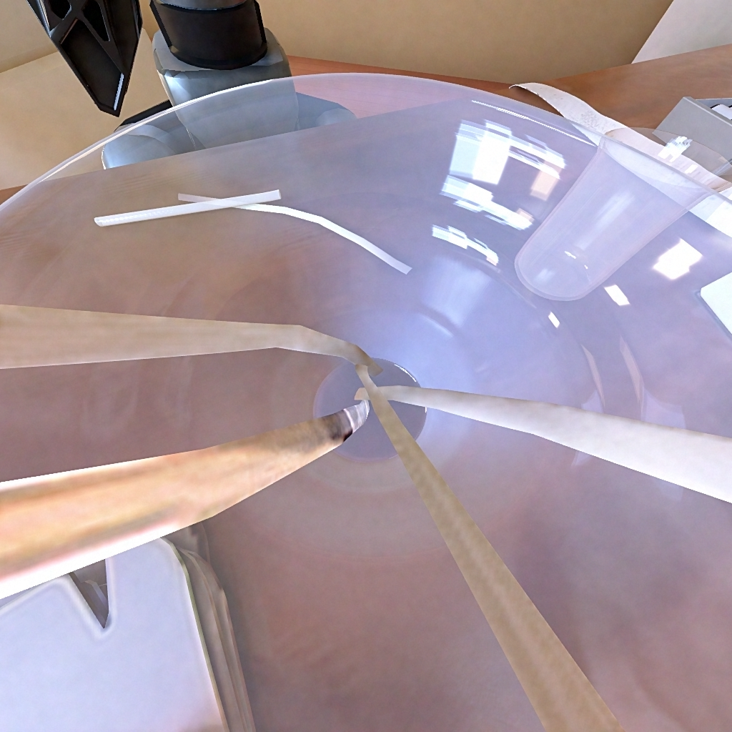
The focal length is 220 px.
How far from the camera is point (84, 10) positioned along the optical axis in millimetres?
76

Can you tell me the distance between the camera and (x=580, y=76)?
300 millimetres

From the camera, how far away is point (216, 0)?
0.19m

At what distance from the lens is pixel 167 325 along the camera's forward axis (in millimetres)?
21

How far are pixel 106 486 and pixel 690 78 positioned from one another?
67.4 cm

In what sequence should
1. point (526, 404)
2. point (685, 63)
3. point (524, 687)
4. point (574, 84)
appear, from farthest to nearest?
1. point (685, 63)
2. point (574, 84)
3. point (526, 404)
4. point (524, 687)

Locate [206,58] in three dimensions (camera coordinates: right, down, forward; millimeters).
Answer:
(-151, -292, 212)

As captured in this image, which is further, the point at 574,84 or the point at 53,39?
the point at 574,84

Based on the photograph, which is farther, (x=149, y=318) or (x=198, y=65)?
(x=198, y=65)

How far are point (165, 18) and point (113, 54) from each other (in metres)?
0.24

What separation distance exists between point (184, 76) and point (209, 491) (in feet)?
1.24

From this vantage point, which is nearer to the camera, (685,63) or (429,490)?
(429,490)

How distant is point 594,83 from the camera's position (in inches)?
11.38

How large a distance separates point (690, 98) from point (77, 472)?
1.505 ft

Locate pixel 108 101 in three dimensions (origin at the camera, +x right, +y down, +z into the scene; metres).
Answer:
(-0.108, -0.111, 0.094)

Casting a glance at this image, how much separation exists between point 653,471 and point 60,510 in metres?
0.05

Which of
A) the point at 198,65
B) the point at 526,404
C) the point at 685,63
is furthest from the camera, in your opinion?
the point at 685,63

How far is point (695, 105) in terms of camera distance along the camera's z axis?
0.673 feet

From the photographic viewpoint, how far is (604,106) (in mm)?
262

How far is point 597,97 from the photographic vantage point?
27.1cm

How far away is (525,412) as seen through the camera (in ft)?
0.13

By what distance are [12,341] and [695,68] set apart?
28.31 inches

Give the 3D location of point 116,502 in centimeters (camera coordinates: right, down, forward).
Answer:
(-2.1, 1.2, 1.9)
